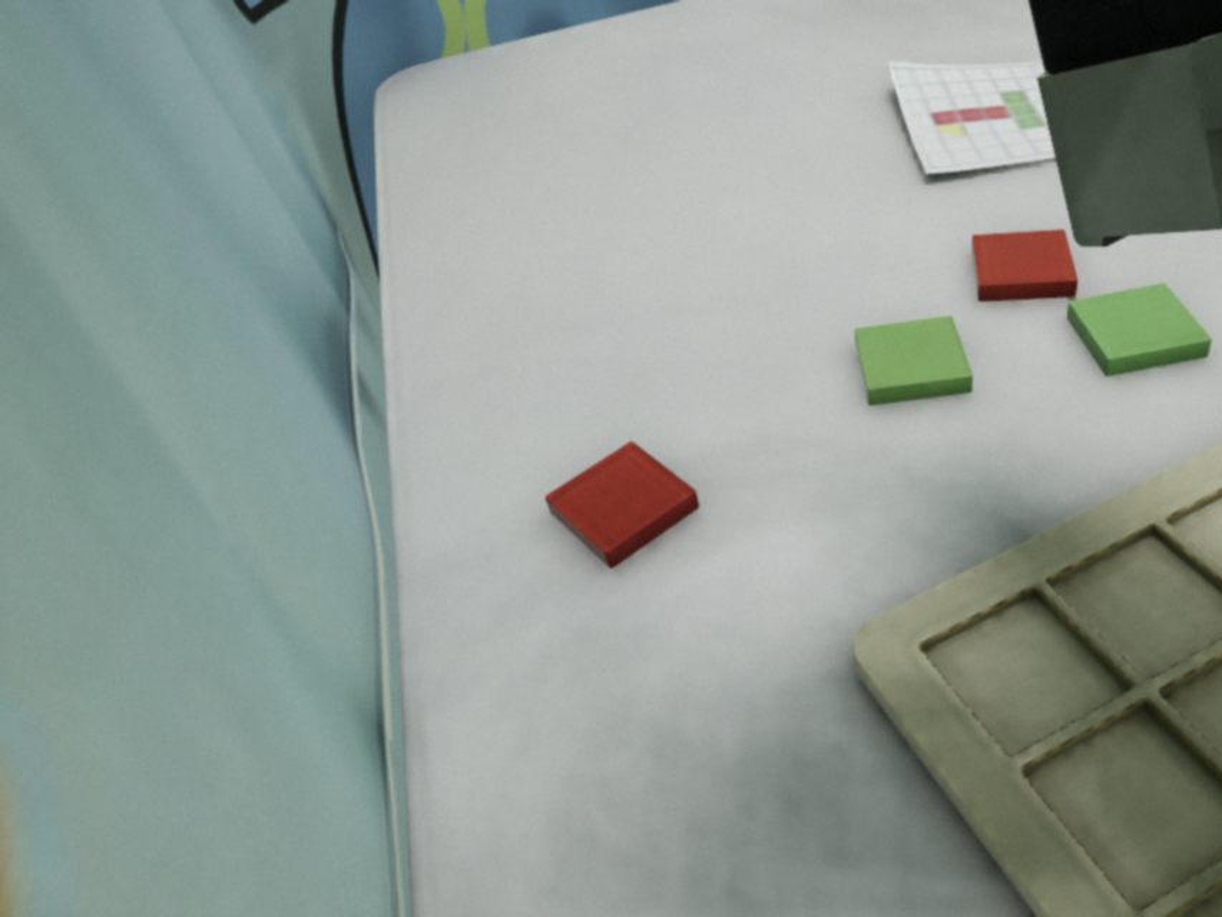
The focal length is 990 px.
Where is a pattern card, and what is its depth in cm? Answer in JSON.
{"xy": [946, 113], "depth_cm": 33.4}
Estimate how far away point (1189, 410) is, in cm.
22.5
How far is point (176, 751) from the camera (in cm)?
10.4
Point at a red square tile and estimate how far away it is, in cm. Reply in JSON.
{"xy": [1002, 265], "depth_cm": 26.6}
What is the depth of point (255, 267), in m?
0.24
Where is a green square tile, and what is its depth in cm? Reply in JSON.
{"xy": [1138, 321], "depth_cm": 24.1}
